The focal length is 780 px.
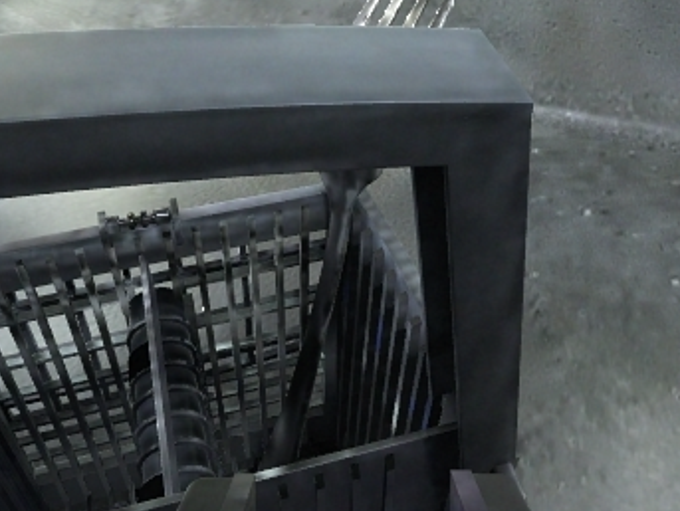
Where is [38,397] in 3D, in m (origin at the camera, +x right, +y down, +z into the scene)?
(-0.089, 0.041, 0.238)

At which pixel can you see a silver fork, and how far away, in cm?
[338,240], 20.5 cm

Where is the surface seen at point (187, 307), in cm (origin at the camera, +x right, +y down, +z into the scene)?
(-4.2, 1.4, 22.0)

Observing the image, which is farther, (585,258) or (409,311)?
(585,258)

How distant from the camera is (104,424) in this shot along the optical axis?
25.0 cm

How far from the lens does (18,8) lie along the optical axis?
487 millimetres

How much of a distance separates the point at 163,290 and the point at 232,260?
2.0 centimetres

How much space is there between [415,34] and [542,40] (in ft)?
1.30

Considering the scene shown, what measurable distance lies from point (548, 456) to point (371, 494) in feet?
0.45

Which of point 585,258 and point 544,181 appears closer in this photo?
point 585,258

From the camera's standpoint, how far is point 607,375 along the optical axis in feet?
1.01

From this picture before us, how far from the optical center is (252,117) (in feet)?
0.26

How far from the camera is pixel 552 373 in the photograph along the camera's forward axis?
0.31m

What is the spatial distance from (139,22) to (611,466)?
36.4 cm

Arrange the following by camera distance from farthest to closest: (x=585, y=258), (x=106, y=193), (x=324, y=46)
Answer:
(x=106, y=193), (x=585, y=258), (x=324, y=46)

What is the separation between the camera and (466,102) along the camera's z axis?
0.279 ft

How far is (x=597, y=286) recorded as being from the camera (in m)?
0.34

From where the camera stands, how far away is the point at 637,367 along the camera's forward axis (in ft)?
1.02
